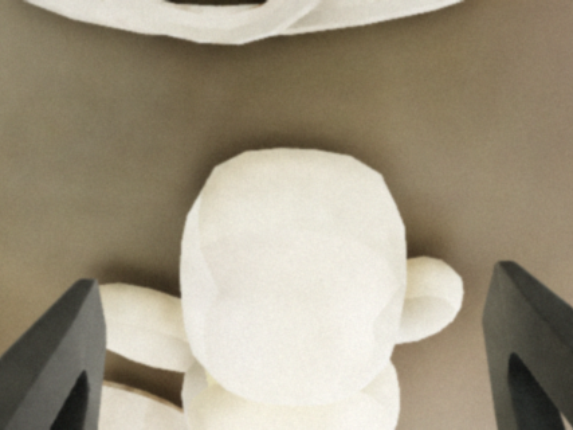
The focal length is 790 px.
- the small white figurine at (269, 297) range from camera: 4.8 in.
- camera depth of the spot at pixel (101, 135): 5.8 in.
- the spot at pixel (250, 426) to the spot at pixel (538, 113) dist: 3.3 in.
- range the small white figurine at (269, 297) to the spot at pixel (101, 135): 1.9 in.
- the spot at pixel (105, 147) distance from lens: 5.9 in.
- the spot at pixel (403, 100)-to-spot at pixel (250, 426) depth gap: 1.0 in.
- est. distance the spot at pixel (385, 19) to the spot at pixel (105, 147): 2.3 in.
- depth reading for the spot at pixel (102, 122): 5.7 in.
